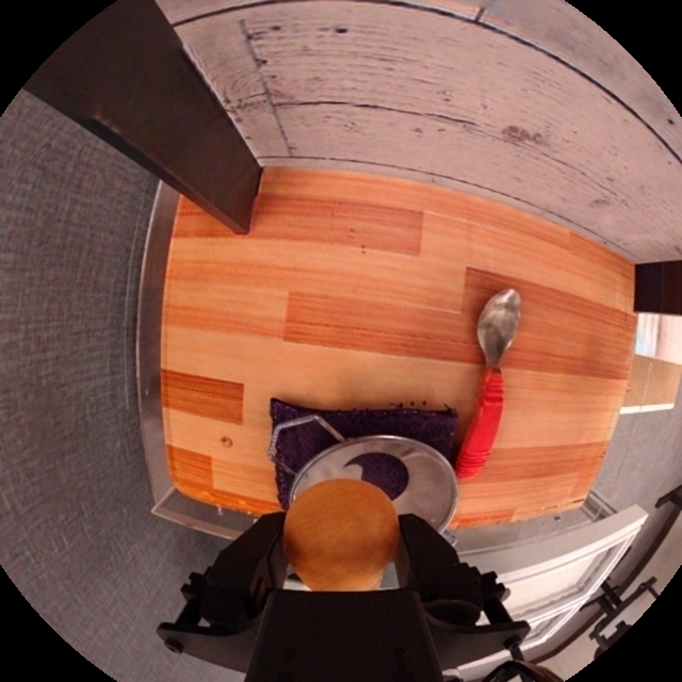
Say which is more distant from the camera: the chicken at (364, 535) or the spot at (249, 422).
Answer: The spot at (249, 422)
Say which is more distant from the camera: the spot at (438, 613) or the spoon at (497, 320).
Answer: The spoon at (497, 320)
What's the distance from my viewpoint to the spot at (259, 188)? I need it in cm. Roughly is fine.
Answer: 15 centimeters
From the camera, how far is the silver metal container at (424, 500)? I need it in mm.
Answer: 154 millimeters
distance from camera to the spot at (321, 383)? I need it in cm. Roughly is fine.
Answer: 17 centimeters
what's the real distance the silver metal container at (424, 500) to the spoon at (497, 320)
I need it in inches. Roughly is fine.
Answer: 5 inches
